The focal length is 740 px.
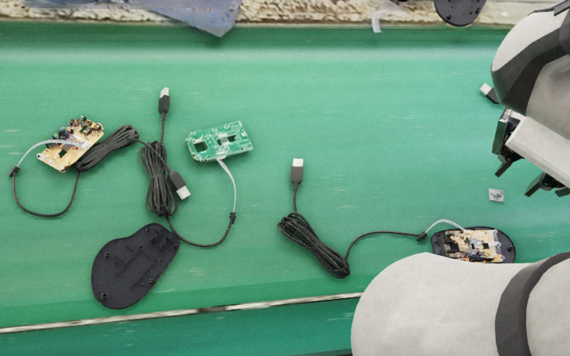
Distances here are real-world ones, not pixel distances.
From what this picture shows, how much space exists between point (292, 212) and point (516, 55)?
35.3 cm

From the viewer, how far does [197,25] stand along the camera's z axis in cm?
98.7

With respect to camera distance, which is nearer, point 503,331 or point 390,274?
point 503,331

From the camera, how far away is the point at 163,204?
2.824 ft

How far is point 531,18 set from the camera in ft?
2.131

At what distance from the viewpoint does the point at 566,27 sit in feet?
1.840

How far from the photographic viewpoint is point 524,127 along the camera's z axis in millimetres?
757

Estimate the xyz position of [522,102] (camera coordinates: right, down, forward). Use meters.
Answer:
(0.209, -0.066, 0.654)

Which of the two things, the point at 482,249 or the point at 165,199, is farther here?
the point at 482,249

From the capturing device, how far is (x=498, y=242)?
0.947m

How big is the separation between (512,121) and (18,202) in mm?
570

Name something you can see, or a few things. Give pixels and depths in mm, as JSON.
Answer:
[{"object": "green circuit board", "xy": [227, 147], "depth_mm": 916}, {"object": "tan circuit board", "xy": [59, 163], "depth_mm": 856}]

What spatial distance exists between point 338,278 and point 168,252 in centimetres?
20.1

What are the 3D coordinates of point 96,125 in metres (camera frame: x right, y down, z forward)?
(-0.223, -0.062, 0.881)

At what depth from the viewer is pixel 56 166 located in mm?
853

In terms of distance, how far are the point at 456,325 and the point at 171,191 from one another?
0.501 metres

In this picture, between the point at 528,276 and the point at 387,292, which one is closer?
the point at 528,276

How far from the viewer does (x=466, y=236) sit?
36.82 inches
